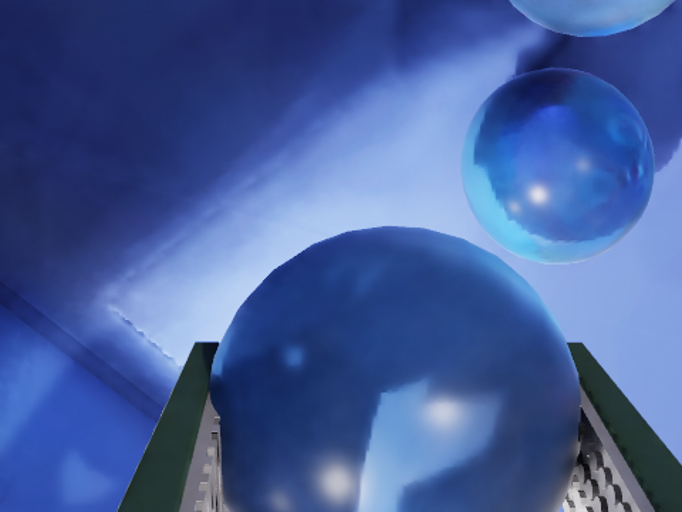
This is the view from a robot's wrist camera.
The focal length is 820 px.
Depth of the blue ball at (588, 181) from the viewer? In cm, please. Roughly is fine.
25 centimeters

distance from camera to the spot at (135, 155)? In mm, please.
311 millimeters

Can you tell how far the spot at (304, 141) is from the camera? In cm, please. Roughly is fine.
31 centimeters

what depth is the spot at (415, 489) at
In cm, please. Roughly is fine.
12 centimeters

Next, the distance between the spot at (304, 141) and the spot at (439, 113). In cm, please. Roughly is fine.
5 centimeters

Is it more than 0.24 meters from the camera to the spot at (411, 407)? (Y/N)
N

